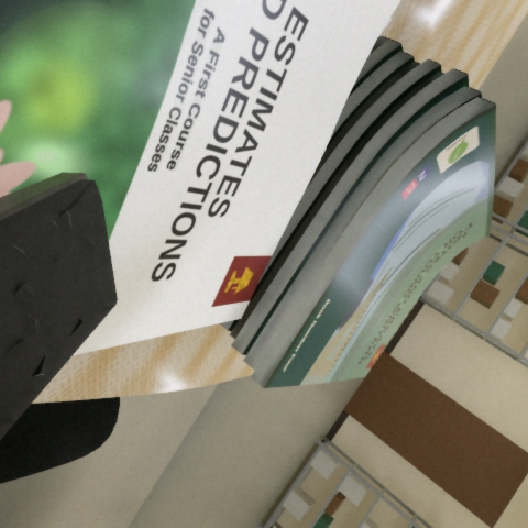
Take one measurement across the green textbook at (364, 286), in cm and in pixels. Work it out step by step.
Actual span ≈ 21.5 cm
Edge pixels: (277, 387), (495, 137)
Apparent span = √((495 − 277)² + (387 − 137)²) = 332 px
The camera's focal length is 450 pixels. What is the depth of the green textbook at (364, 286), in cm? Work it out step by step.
Distance = focal length × actual span / apparent span = 450 × 21.5 / 332 = 29.1 cm
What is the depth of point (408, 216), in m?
0.311
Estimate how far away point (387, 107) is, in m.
0.284
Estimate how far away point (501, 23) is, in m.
0.933
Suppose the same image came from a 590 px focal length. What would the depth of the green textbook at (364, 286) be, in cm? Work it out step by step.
Distance = focal length × actual span / apparent span = 590 × 21.5 / 332 = 38.2 cm
